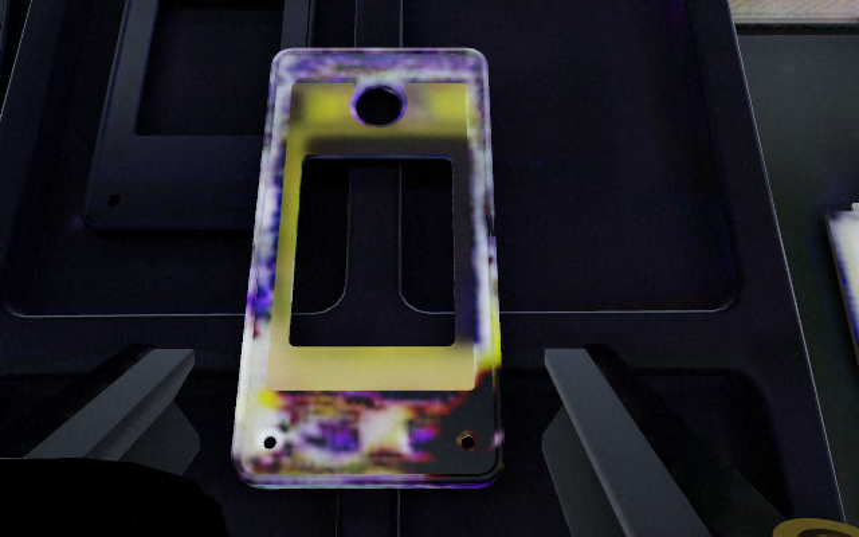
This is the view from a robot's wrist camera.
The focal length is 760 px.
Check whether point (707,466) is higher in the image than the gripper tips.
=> nope
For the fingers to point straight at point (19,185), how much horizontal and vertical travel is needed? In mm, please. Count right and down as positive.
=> (-85, -37)
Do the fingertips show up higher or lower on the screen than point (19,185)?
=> lower
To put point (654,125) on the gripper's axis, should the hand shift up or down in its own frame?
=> up
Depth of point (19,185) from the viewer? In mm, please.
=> 177
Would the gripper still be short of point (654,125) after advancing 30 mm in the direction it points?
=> yep
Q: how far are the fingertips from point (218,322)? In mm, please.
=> 38
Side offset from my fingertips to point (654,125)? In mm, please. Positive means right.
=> 71
